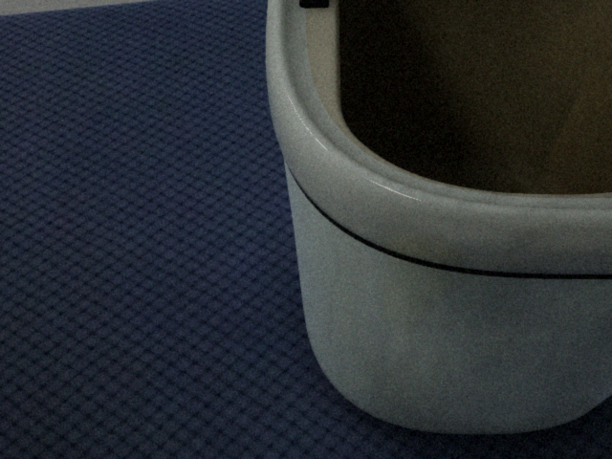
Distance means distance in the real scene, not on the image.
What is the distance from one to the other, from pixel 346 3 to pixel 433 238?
115 mm

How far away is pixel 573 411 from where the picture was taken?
0.619 feet

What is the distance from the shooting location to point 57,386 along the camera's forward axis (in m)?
0.225

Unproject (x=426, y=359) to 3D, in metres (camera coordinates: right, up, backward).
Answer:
(0.030, -0.032, -0.153)

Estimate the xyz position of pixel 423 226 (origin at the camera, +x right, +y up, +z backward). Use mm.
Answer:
(20, 1, -104)

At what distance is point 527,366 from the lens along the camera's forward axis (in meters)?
0.152

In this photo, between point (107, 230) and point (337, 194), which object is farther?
point (107, 230)

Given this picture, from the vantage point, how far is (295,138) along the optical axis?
113 mm

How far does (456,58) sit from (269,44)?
4.79 inches

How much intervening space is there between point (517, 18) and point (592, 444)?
14.6cm

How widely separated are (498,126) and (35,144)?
0.210 metres

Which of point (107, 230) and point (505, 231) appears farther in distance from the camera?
point (107, 230)

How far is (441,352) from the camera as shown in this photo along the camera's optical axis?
0.148 metres

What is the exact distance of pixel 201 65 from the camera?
318 mm

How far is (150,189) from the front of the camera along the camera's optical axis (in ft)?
0.899

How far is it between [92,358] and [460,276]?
162 millimetres

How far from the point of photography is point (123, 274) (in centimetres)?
25.0

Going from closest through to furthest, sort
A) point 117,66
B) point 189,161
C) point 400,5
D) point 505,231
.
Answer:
point 505,231 < point 400,5 < point 189,161 < point 117,66

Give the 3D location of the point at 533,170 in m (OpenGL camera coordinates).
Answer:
(0.095, 0.025, -0.259)

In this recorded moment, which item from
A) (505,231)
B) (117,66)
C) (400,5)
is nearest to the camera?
(505,231)

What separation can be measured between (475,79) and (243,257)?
114 mm

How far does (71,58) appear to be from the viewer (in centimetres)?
32.5

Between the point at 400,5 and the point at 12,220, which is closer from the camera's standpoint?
the point at 400,5
